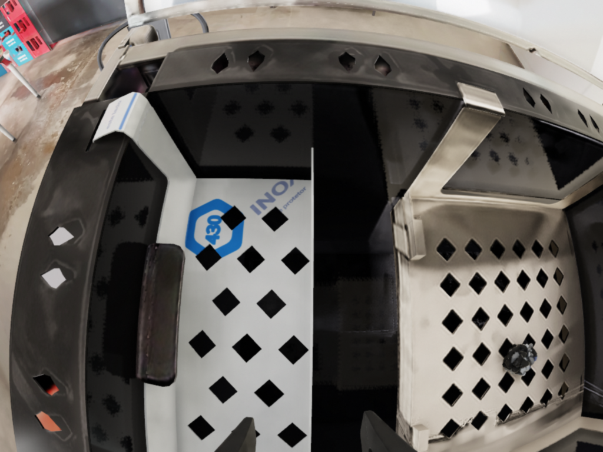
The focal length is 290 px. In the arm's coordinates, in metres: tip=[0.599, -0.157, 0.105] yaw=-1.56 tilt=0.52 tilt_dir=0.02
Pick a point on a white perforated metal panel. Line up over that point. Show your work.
White perforated metal panel: at (213, 197)
Where the gripper would land: (305, 390)
Error right in the picture ≈ -0.067 m
Error up in the picture ≈ 0.128 m
Picture right, in the arm's axes = (cos(yaw), sin(yaw)) = (cos(-1.56), sin(-1.56)) = (0.011, -1.000)
Picture up, in the arm's axes = (-sin(yaw), cos(yaw)) = (1.000, 0.011)
Move = error right × picture right + error up × picture up = -0.067 × (0.011, -1.000) + 0.128 × (1.000, 0.011) = (0.127, 0.068) m
New position = tip + move = (0.599, -0.157) + (0.127, 0.068) = (0.726, -0.089) m
Length of the move = √(0.127² + 0.068²) = 0.144 m
Lined up to begin with (within 0.02 m)? 0.144 ≥ 0.02, so no
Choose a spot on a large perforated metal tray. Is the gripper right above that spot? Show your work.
Large perforated metal tray: at (423, 403)
Where the gripper would land: (305, 390)
Error right in the picture ≈ 0.088 m
Error up in the picture ≈ -0.024 m
Picture right, in the arm's axes = (cos(yaw), sin(yaw)) = (cos(-1.56), sin(-1.56)) = (0.011, -1.000)
Picture up, in the arm's axes = (-sin(yaw), cos(yaw)) = (1.000, 0.011)
Move = error right × picture right + error up × picture up = 0.088 × (0.011, -1.000) + (-0.024) × (1.000, 0.011) = (-0.023, -0.088) m
New position = tip + move = (0.599, -0.157) + (-0.023, -0.088) = (0.576, -0.245) m
Length of the move = √((-0.023)² + (-0.088)²) = 0.091 m
Lined up (within 0.02 m)? 0.091 ≥ 0.02, so no
